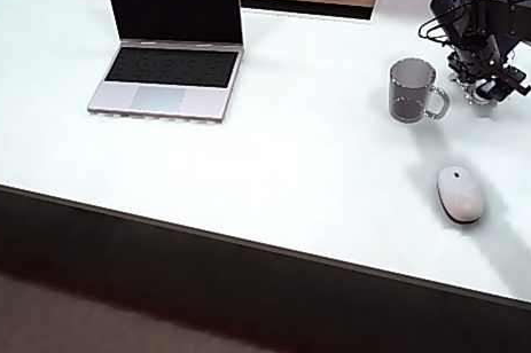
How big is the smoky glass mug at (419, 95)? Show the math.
Actual size ~ 10.9 cm
Edges: (419, 58), (419, 121)
Apparent size = 121 - 58 = 63 px
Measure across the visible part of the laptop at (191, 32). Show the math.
Actual size ~ 28.0 cm
Edges: (116, 27), (243, 37)
Apparent size = sqrt((243 - 116)**2 + (37 - 27)**2) = 127 px
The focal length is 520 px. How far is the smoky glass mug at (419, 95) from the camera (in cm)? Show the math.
Depth = focal length * actual size / apparent size = 520 * 10.9 / 63 = 90.0 cm
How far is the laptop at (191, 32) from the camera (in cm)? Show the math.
Depth = focal length * actual size / apparent size = 520 * 28.0 / 127 = 114.6 cm
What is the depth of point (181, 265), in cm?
165.8
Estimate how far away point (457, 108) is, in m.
0.945
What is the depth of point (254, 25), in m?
1.155
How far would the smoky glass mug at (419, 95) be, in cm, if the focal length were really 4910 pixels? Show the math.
Depth = focal length * actual size / apparent size = 4910 * 10.9 / 63 = 849.5 cm
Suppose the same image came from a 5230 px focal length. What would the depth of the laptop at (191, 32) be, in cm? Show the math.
Depth = focal length * actual size / apparent size = 5230 * 28.0 / 127 = 1153.1 cm
